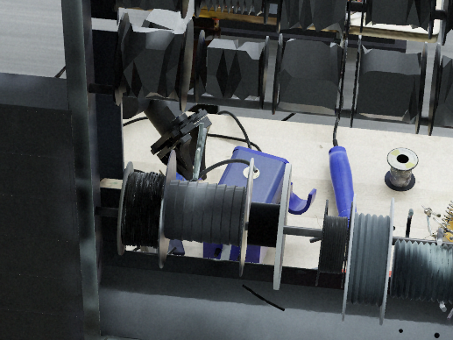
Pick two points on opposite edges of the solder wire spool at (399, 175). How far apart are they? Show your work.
Actual size ≈ 7.6 cm
Endpoints: (397, 190), (404, 148)
Apparent size = √((404 - 397)² + (190 - 148)²) = 43 px
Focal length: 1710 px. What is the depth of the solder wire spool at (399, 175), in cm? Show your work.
Depth = focal length · actual size / apparent size = 1710 · 7.6 / 43 = 302.2 cm
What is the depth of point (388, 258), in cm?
224.0
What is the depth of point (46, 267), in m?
2.270
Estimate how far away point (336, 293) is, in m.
2.477
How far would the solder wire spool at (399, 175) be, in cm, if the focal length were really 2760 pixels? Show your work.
Depth = focal length · actual size / apparent size = 2760 · 7.6 / 43 = 487.8 cm
